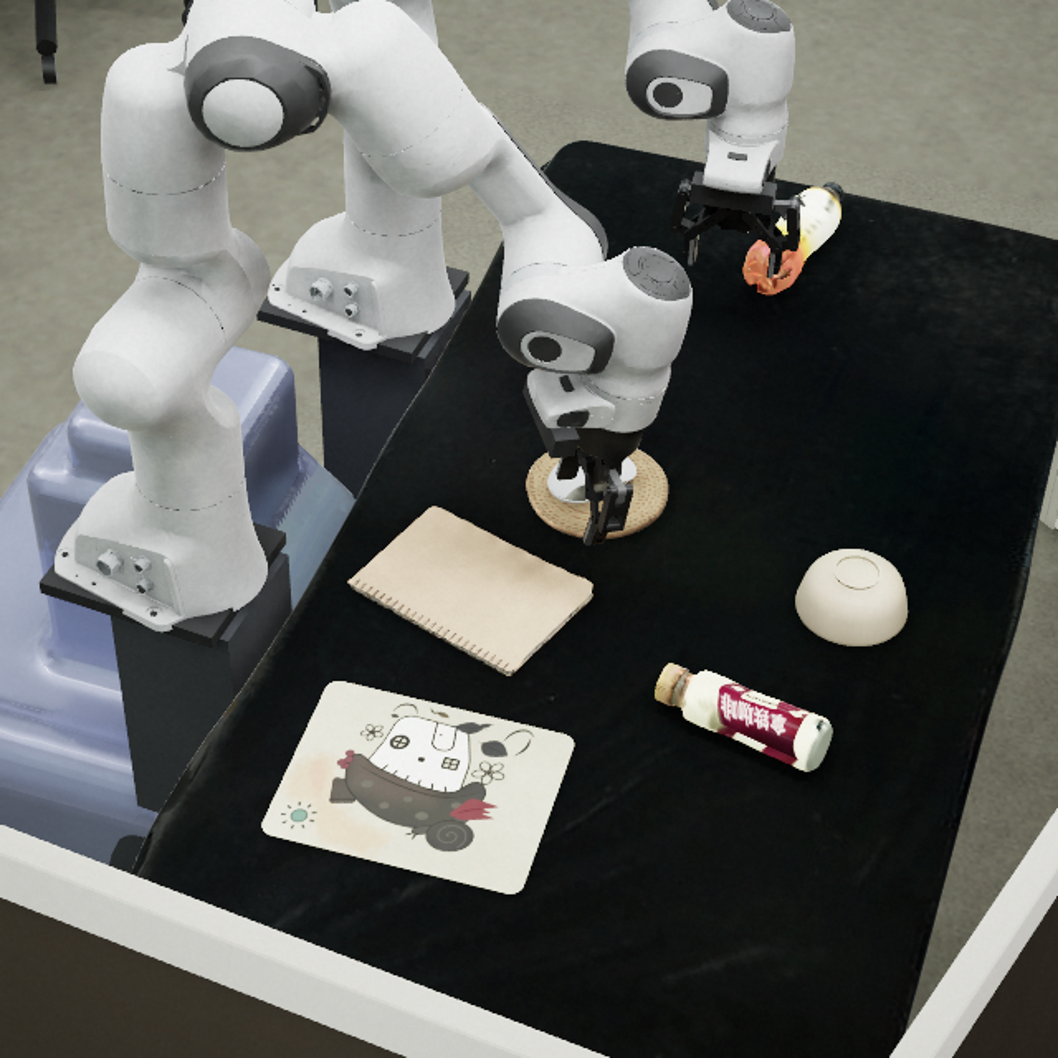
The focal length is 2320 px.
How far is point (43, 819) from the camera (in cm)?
275.8
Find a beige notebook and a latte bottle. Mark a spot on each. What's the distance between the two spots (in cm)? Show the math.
Beige notebook: at (443, 577), depth ≈ 245.2 cm
Latte bottle: at (800, 746), depth ≈ 224.8 cm
Difference in the image plane ≈ 38.8 cm
Depth difference = 245.2 - 224.8 = 20.4 cm
Total distance = √(difference in the image plane² + depth difference²) = √(38.8² + 20.4²) = 43.8 cm
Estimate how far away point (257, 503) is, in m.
2.662
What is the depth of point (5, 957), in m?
0.964
